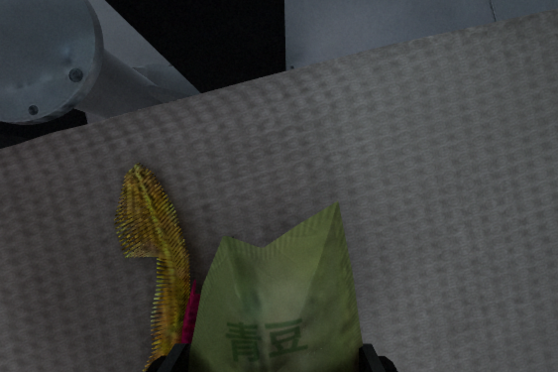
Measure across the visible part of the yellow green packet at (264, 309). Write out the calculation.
True size ≈ 6.8 cm
Edge pixels: (198, 309), (357, 309)
Size in pixels = 357 − 198 = 159 px
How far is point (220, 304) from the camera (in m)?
0.14
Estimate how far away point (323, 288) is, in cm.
13.4
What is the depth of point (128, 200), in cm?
22.1
